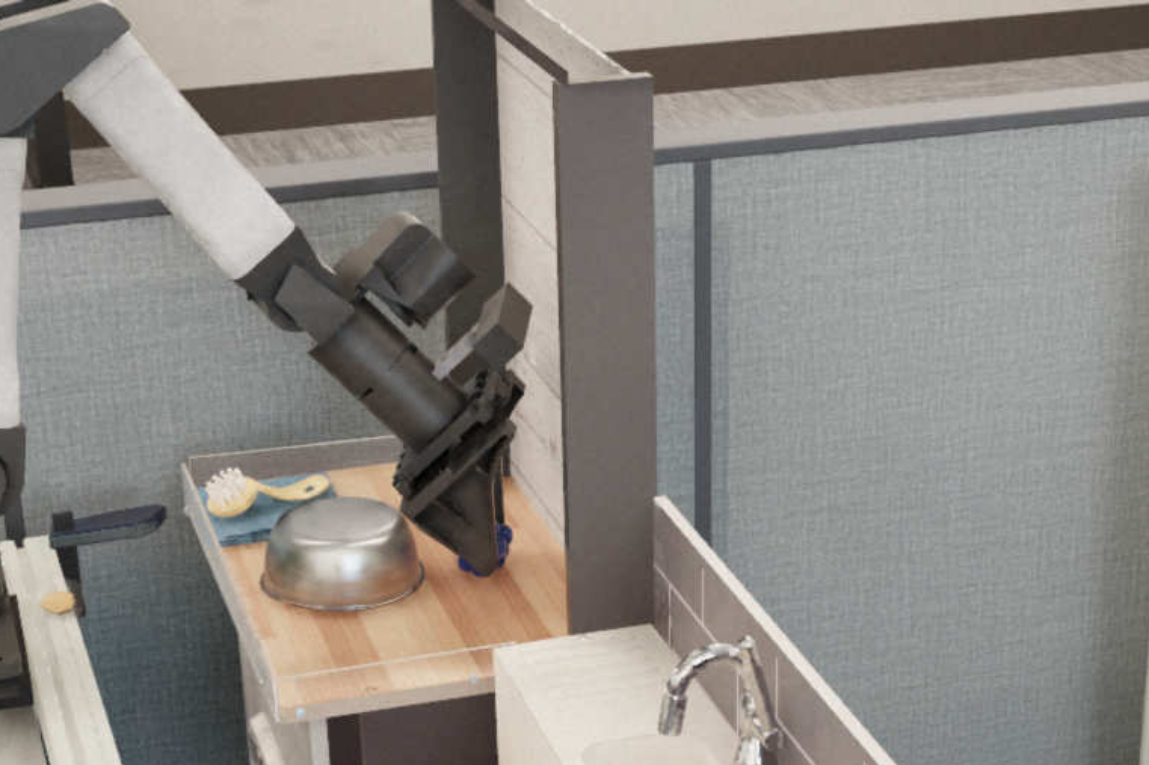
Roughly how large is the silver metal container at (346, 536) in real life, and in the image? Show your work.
True size ~ 10.8 cm
Edges: (266, 553), (417, 553)
Size in the image = 417 - 266 = 151 px
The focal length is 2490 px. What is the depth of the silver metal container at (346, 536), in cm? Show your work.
Depth = focal length * true size / size in the image = 2490 * 10.8 / 151 = 178.1 cm
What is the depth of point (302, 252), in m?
1.673
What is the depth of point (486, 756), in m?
1.692
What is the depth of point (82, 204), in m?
1.903
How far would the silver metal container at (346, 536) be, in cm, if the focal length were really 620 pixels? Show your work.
Depth = focal length * true size / size in the image = 620 * 10.8 / 151 = 44.3 cm
